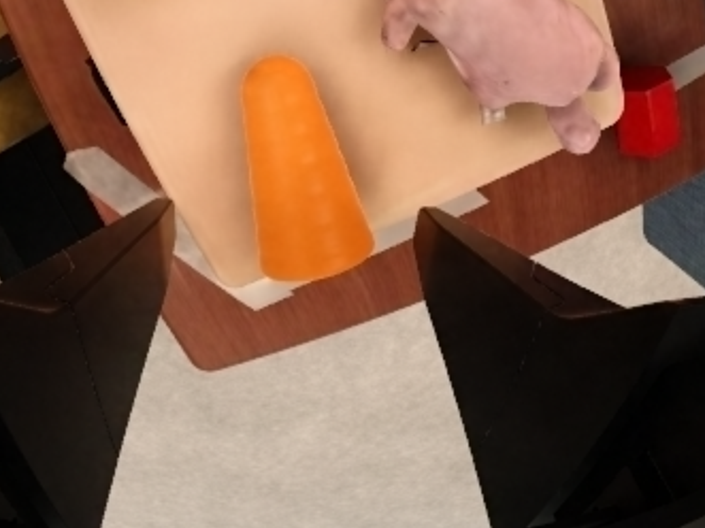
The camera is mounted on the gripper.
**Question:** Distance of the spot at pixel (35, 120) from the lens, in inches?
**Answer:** Around 26.0in

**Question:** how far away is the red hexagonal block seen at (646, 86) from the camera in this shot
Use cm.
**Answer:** Around 21.8cm

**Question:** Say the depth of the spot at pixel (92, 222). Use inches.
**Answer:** Around 19.6in

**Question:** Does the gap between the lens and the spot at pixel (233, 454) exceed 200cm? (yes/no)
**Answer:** No

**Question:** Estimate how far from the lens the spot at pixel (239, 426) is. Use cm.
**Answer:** Around 128.6cm

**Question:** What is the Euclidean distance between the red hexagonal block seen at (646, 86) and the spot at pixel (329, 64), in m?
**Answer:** Around 0.190m

